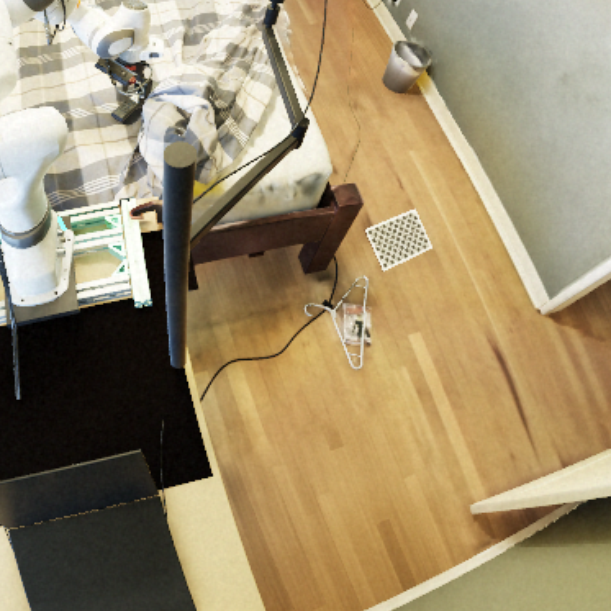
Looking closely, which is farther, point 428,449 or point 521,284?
point 521,284

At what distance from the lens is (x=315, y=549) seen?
1.658 m

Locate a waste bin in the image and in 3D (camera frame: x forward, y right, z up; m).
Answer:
(397,76), at (2.585, 0.468, 1.261)

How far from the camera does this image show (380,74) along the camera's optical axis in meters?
2.741

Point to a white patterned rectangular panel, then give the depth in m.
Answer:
(400, 230), 2.240 m

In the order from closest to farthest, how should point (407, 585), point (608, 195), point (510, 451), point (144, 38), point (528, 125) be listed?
point (144, 38) < point (407, 585) < point (608, 195) < point (510, 451) < point (528, 125)

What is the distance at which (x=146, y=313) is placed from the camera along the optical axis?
3.693 feet

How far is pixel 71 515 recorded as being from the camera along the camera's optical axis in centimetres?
89.8

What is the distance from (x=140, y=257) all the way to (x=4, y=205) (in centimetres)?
35.3

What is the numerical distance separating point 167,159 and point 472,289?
199.2 cm

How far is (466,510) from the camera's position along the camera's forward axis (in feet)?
6.002

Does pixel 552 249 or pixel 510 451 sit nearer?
pixel 510 451

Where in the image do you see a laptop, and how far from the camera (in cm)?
(64, 572), 84.9 cm

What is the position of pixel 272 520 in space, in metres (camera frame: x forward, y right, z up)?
(1.673, -0.128, -0.740)

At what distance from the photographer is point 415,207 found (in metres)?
2.380

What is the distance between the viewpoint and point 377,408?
1928 millimetres

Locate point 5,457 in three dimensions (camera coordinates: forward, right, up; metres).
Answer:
(0.926, -0.642, -0.303)

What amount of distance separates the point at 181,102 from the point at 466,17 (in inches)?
69.88

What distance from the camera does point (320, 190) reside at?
164.1 cm

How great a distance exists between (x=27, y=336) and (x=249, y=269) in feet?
3.626
